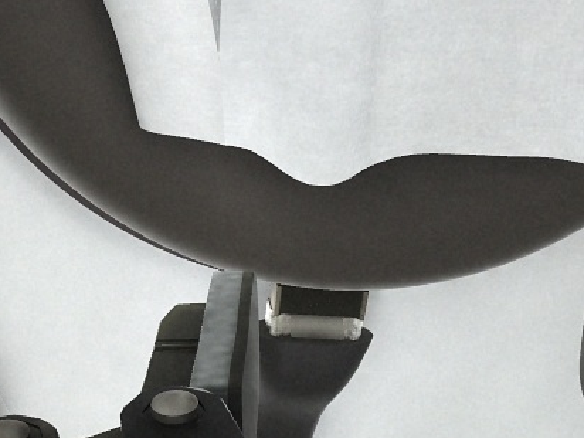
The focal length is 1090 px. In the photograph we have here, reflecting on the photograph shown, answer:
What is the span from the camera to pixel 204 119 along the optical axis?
0.298 metres

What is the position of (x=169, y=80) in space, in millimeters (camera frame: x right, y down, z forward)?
(-33, -37, 295)

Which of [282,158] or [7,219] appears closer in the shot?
[282,158]

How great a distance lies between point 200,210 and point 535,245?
115 millimetres

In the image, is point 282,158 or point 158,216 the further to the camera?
point 158,216

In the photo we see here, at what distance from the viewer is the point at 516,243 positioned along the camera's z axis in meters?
0.362

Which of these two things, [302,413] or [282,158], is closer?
[282,158]

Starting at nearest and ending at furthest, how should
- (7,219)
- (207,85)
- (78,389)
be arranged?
(207,85)
(7,219)
(78,389)

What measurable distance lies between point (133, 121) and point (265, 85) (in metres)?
0.053

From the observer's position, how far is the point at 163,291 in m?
0.438

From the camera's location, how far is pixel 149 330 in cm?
44.5

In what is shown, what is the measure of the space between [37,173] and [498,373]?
0.707ft

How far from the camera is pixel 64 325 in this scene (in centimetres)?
43.9

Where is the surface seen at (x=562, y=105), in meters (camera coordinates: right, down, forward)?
(0.076, -0.032, 0.307)

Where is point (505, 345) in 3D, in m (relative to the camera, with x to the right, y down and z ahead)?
(0.093, 0.055, 0.470)

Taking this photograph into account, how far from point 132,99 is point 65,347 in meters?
0.155

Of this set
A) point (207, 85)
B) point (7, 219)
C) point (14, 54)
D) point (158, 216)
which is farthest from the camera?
point (7, 219)

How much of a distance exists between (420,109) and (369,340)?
124 millimetres

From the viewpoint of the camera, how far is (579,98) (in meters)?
0.306

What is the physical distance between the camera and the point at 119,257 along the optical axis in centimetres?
42.8

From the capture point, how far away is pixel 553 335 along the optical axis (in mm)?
471

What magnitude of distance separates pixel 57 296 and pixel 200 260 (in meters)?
0.093

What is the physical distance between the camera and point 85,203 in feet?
1.286
